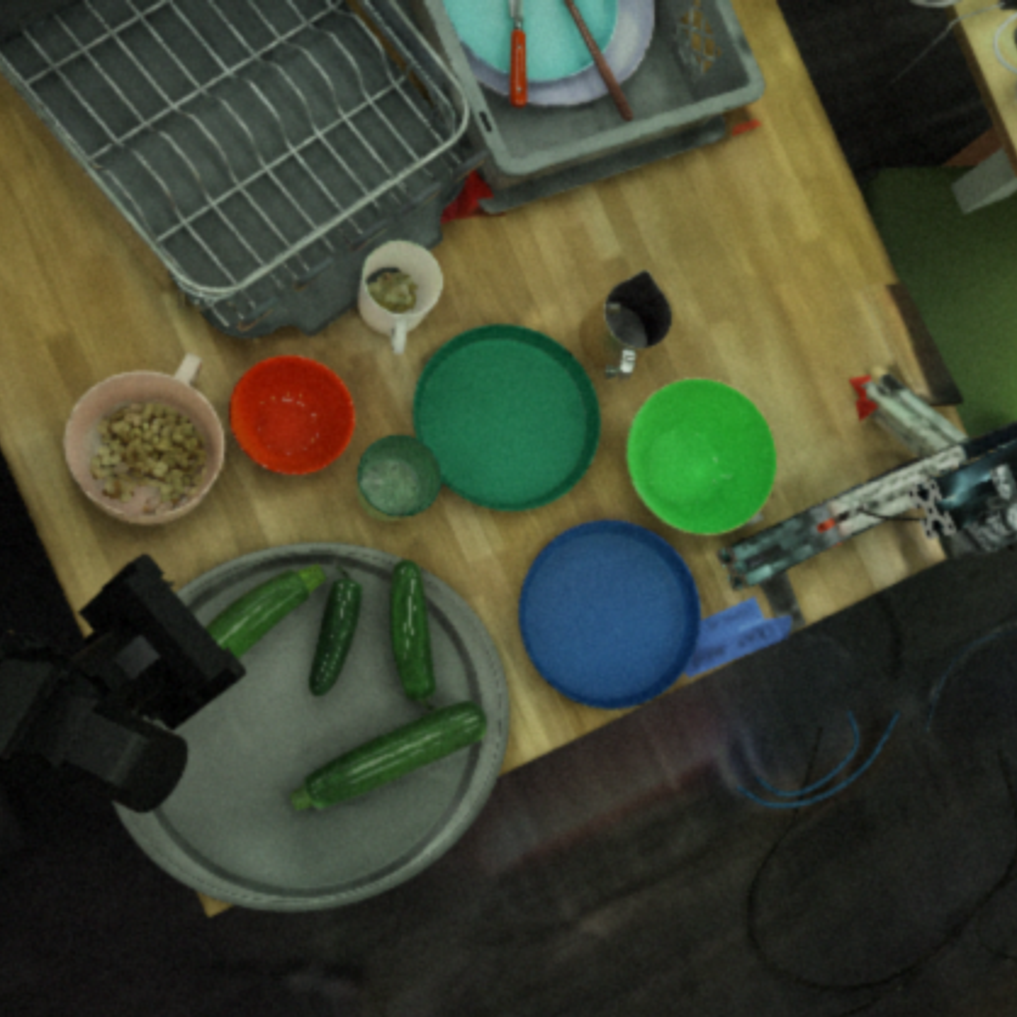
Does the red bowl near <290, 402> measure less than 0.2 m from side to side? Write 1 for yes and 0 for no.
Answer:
1
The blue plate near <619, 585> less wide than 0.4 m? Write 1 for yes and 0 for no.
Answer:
1
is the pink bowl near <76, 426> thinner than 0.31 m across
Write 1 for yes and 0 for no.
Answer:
1
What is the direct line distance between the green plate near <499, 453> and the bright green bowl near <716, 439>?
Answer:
0.22 m
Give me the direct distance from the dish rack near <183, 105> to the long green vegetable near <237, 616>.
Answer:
0.48 m
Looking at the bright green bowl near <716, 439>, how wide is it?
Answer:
0.16 m
